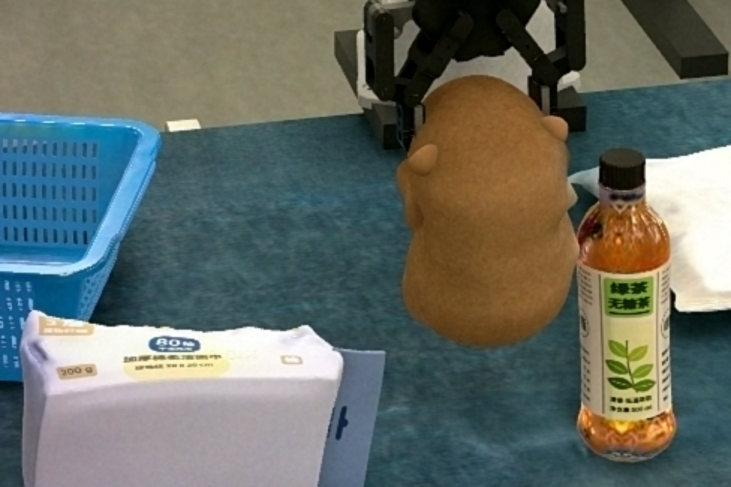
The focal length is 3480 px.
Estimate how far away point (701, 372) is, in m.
2.483
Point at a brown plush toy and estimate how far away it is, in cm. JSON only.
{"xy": [480, 165], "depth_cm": 215.1}
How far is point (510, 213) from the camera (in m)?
2.160
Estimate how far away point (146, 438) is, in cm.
222.9
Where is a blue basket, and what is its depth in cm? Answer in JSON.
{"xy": [26, 276], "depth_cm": 238.3}
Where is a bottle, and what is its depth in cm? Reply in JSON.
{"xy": [617, 233], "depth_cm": 230.1}
